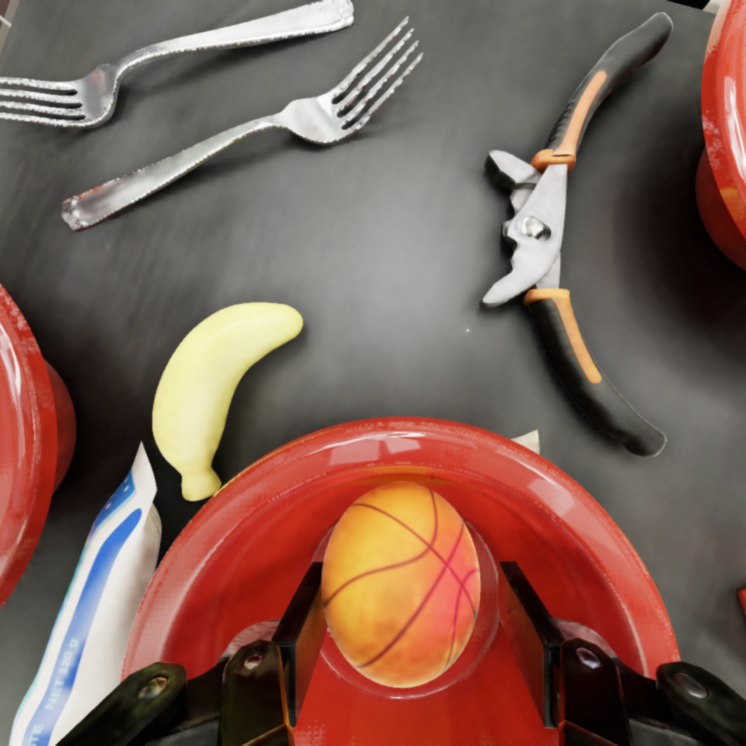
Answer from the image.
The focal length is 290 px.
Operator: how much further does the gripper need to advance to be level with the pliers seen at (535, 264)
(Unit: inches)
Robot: ~0.4 in
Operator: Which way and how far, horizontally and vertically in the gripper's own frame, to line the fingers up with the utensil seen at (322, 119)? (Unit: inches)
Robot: 1.8 in left, then 8.3 in up
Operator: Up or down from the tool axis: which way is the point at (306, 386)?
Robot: Up
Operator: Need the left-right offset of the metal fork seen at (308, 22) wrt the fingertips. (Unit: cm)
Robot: 5.2 cm left
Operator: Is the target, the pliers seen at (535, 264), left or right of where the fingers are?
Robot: Right
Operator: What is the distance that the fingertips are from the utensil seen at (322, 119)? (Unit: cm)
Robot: ~21.7 cm
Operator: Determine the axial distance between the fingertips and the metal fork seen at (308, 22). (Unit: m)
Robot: ~0.019 m
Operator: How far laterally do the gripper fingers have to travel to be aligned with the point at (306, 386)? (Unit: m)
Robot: 0.052 m left
